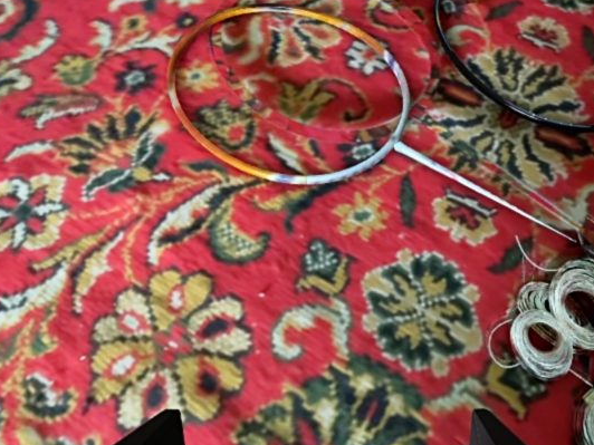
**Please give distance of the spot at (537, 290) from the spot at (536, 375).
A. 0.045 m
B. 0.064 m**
B

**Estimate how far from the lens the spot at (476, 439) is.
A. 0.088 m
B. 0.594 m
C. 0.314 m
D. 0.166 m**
A

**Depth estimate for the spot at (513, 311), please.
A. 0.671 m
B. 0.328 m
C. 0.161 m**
B

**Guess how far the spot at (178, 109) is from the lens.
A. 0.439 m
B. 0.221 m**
A

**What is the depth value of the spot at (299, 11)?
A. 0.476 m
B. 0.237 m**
A

